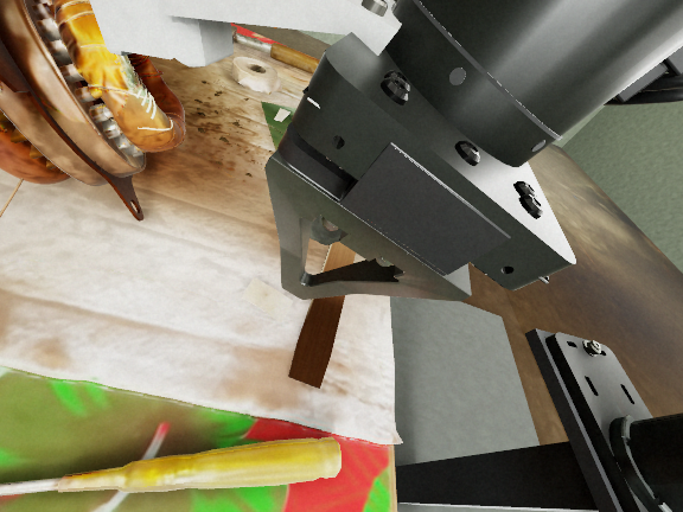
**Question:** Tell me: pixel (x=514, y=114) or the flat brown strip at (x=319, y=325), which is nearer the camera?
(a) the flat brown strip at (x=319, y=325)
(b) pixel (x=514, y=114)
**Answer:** b

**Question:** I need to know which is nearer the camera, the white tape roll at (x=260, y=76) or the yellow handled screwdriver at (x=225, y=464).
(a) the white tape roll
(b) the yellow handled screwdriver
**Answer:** b

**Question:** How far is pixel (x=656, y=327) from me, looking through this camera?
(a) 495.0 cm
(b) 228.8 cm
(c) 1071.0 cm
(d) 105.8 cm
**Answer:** d

